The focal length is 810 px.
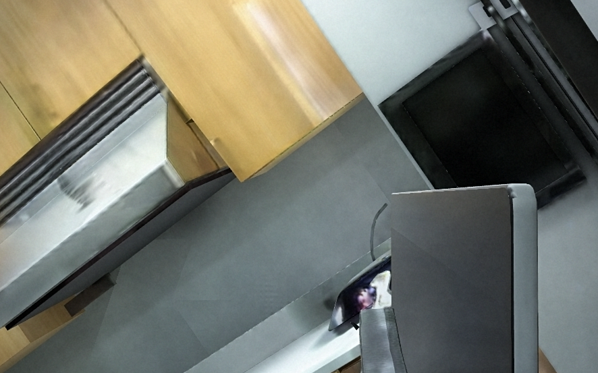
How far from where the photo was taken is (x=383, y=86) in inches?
64.74

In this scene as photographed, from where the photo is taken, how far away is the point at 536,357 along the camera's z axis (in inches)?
5.73

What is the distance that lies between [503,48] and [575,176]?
28.4 cm

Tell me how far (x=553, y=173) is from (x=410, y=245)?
1.302 meters

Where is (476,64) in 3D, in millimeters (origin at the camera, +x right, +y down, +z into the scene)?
(347, -239, 1580)

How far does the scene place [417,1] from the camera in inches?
62.87

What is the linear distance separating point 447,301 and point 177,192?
1.903 m

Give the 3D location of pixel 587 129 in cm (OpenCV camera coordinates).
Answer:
(55.3, -10.9, 155.0)

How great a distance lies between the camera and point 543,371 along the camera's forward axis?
1.791m

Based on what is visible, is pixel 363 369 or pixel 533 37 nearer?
pixel 363 369

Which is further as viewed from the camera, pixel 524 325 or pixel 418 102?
pixel 418 102

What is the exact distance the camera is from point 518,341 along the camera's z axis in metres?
0.146

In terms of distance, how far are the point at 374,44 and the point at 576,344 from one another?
726 millimetres

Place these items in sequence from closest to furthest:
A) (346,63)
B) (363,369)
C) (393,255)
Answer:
(363,369)
(393,255)
(346,63)

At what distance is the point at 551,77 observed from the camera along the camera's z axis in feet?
5.099

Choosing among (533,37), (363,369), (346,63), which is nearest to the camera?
(363,369)

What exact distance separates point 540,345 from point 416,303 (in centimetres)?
141.6

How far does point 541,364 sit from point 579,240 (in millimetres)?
353

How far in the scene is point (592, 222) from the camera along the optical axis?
1573 mm

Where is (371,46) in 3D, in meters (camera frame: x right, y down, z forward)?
(0.147, -0.285, 1.637)

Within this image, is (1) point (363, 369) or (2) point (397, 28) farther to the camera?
(2) point (397, 28)

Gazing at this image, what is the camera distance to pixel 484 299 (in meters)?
0.173

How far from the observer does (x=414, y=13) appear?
1.603 m
